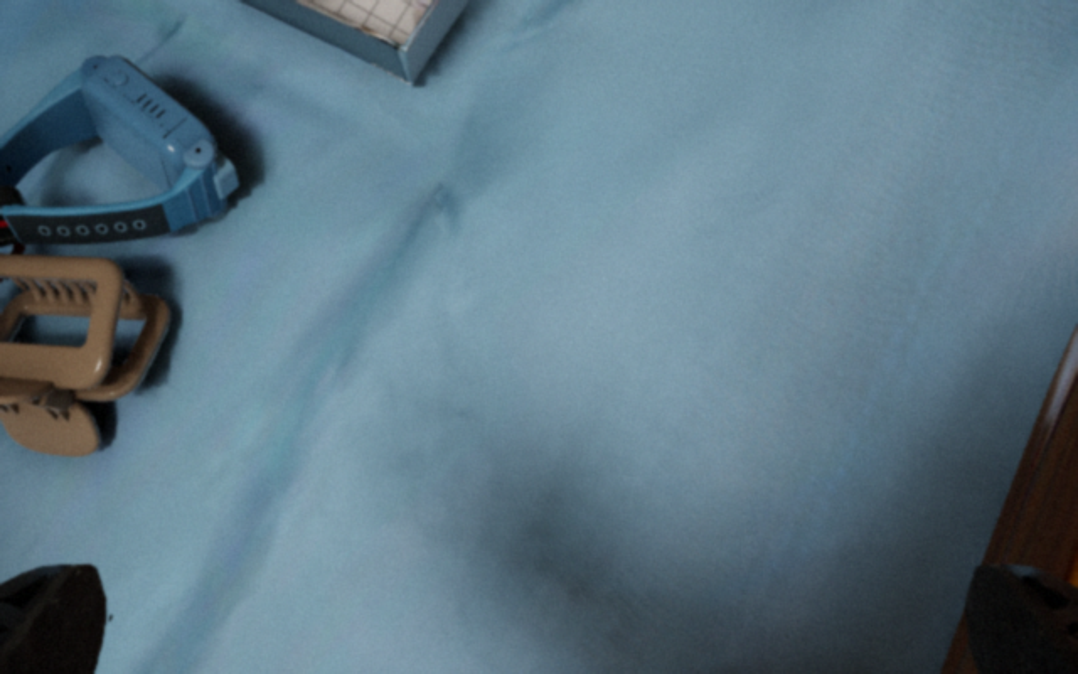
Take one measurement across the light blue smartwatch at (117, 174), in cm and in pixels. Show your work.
Real size ≈ 5.5 cm
Endpoints: (114, 55), (120, 240)
Apparent size = √((120 − 114)² + (240 − 55)²) = 185 px
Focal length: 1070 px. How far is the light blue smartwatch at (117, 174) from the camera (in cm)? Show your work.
Depth = focal length × real size ÷ apparent size = 1070 × 5.5 ÷ 185 = 31.8 cm
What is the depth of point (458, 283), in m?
0.318
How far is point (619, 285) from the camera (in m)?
0.309
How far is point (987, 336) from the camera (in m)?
0.309
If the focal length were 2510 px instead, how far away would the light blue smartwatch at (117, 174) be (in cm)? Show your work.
Depth = focal length × real size ÷ apparent size = 2510 × 5.5 ÷ 185 = 74.6 cm
